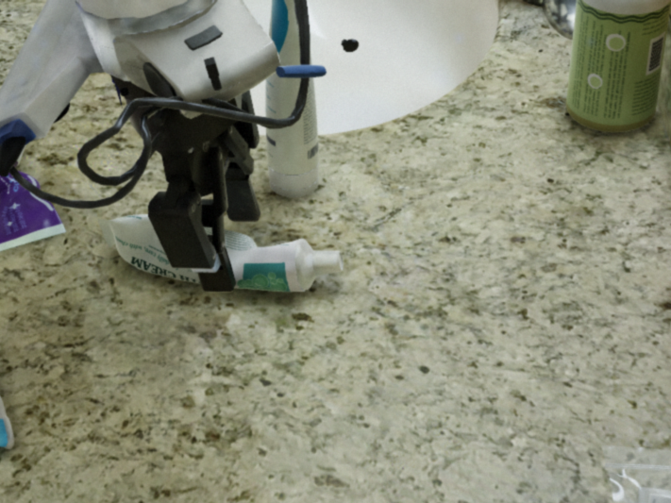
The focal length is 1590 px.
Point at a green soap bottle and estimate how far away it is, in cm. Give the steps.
Position in the image: (615, 41)
Edge pixels: (570, 59), (661, 68)
Apparent span = √((661 − 570)² + (68 − 59)²) = 91 px
Actual span ≈ 6.6 cm
Distance = focal length × actual span ÷ apparent span = 1590 × 6.6 ÷ 91 = 115.3 cm
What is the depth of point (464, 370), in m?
0.993
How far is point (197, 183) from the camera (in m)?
0.972
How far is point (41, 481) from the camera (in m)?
0.934
